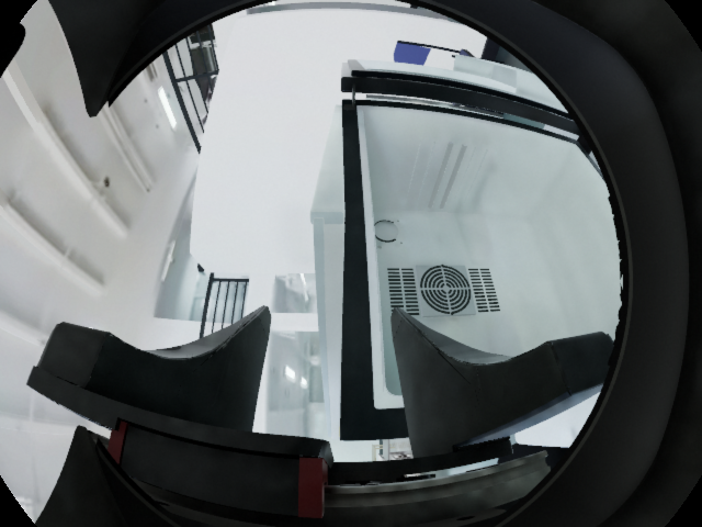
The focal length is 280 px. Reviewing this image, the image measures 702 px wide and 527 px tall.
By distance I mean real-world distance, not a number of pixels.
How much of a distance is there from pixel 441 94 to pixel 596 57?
0.442m

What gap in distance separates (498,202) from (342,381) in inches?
20.26

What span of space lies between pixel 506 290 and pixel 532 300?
6.1 centimetres

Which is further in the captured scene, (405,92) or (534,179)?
(534,179)

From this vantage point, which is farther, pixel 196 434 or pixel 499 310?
pixel 499 310

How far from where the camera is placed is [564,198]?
43.8cm

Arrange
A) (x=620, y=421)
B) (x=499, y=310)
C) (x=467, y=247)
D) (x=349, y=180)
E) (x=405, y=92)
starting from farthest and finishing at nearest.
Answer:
(x=467, y=247)
(x=499, y=310)
(x=405, y=92)
(x=349, y=180)
(x=620, y=421)

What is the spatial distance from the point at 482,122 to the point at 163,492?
1.631ft

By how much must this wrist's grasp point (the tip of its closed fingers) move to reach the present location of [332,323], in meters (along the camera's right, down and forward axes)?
(0.005, 0.000, -0.048)

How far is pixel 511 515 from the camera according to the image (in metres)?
0.009

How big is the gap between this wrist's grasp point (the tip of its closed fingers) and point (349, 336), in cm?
5.4

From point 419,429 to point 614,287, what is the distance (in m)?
0.455

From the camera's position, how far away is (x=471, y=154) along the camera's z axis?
0.432 m

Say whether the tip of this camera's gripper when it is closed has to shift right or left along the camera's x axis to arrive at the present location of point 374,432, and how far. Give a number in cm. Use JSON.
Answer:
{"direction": "right", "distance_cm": 2.6}

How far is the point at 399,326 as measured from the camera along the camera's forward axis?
133 millimetres

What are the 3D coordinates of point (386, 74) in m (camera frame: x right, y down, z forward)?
(0.053, -0.279, 0.350)

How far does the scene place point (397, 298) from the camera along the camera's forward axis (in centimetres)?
44.6

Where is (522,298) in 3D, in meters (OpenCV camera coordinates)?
(0.317, 0.064, 0.453)

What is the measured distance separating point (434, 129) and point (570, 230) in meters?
0.327

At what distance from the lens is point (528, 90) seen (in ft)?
1.207

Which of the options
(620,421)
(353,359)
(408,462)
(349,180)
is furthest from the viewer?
(349,180)

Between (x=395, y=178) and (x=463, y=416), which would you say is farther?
(x=395, y=178)

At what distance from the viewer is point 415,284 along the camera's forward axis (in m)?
0.461

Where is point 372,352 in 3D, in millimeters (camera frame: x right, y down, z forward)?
(15, 61, 185)

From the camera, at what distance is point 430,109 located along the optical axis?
380 millimetres

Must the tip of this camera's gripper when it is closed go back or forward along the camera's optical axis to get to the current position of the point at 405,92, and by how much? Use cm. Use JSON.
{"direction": "forward", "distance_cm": 21.7}

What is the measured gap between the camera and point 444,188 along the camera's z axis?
0.500m
